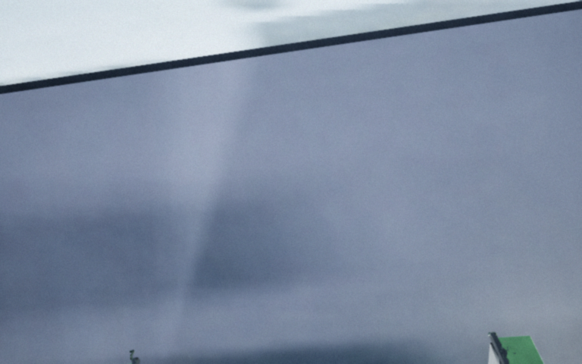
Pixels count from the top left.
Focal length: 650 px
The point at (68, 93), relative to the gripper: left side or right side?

Left.

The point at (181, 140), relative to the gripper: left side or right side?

Left.

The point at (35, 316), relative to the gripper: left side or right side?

Left.

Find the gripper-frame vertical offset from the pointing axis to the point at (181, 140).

2.9 centimeters up.

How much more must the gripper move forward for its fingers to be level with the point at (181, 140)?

7.5 centimeters.

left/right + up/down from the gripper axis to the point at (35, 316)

9.0 centimeters left, 2.4 centimeters down.

